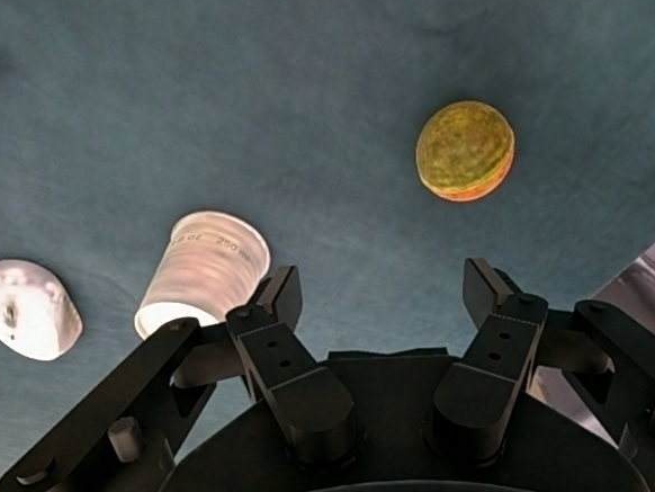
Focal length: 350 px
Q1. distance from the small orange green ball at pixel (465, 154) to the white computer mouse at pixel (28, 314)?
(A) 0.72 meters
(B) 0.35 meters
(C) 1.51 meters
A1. B

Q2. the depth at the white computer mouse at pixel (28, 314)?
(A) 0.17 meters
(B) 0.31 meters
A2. B

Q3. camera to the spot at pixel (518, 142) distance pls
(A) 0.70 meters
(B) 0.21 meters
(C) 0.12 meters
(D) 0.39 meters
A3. B

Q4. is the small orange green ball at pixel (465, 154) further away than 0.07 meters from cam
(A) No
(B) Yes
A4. B

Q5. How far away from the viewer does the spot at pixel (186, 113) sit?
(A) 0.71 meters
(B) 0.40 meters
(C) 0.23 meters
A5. C

